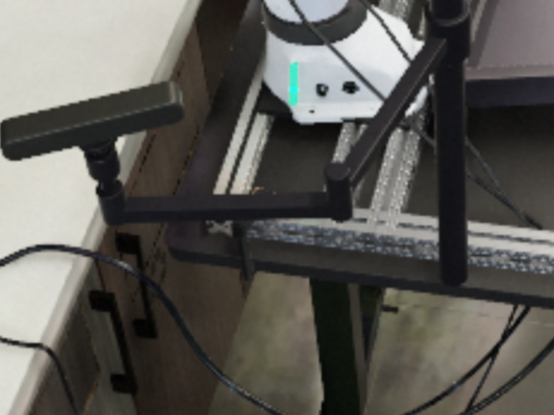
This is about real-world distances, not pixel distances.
The distance from the spot at (226, 197) to the spot at (49, 137) is 0.2 metres.
The camera sees the spot at (147, 92) at a depth of 1.6 metres.
From the look of it, the spot at (516, 166) is 2.2 metres from the camera.
In camera coordinates, the spot at (303, 82) has a depth of 2.3 metres.
The depth of the spot at (344, 176) is 1.7 metres.
From the spot at (348, 267) to the spot at (516, 166) it is 0.3 metres.
In the depth comparison of the spot at (348, 267) and the spot at (49, 137), the closer one is the spot at (49, 137).
The direct distance between the spot at (303, 82) and the spot at (147, 92) works out to 0.7 metres.
